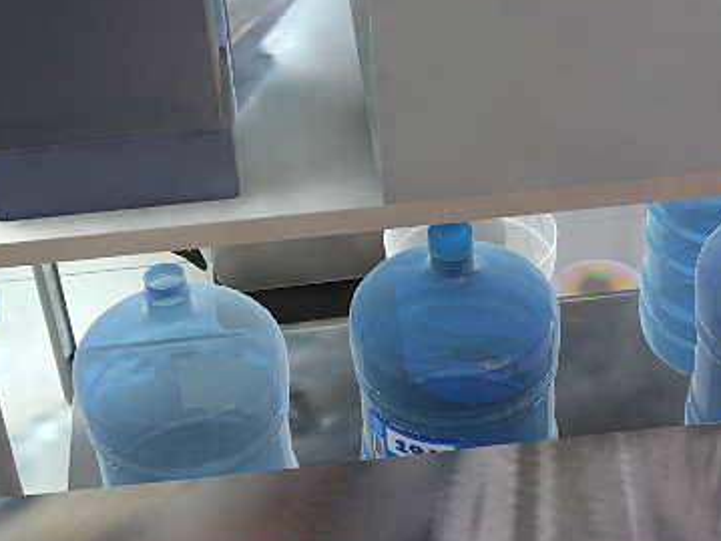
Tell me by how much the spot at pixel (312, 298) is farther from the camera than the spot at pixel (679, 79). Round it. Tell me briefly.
Roughly 4 feet.

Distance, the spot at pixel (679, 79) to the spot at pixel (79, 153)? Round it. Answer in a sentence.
I get 2 feet.

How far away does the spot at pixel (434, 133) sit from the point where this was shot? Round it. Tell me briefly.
Close to 6 feet.

